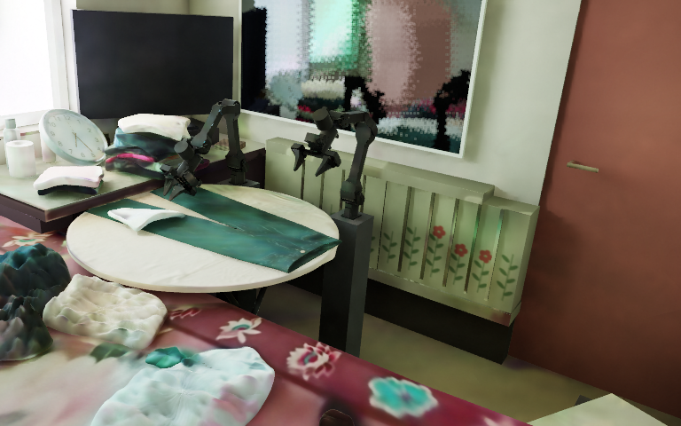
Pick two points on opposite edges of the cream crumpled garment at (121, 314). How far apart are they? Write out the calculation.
True size ≈ 31.2 cm
Endpoints: (53, 298), (162, 325)
Size in pixels = √((162 - 53)² + (325 - 298)²) = 112 px
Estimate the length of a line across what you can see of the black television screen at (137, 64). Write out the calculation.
True size ≈ 76.0 cm
Endpoints: (73, 64), (233, 64)
Size in pixels = 233 - 73 = 160 px
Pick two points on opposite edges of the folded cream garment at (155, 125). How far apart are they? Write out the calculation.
True size ≈ 28.2 cm
Endpoints: (118, 121), (186, 129)
Size in pixels = √((186 - 118)² + (129 - 121)²) = 68 px
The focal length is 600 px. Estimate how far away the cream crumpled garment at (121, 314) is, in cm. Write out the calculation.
Distance = focal length · true size / size in pixels = 600 · 31.2 / 112 = 167.1 cm
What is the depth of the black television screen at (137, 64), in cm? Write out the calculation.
Distance = focal length · true size / size in pixels = 600 · 76.0 / 160 = 285.0 cm
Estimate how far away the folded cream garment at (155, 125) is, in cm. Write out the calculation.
Distance = focal length · true size / size in pixels = 600 · 28.2 / 68 = 248.8 cm
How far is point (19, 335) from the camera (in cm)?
156.2
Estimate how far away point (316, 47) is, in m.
2.897
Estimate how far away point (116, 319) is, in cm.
168.1
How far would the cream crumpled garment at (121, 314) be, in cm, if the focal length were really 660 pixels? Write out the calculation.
Distance = focal length · true size / size in pixels = 660 · 31.2 / 112 = 183.9 cm
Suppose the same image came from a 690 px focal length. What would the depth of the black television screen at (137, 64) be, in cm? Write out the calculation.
Distance = focal length · true size / size in pixels = 690 · 76.0 / 160 = 327.8 cm
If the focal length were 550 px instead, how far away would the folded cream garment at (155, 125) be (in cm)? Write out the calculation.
Distance = focal length · true size / size in pixels = 550 · 28.2 / 68 = 228.1 cm
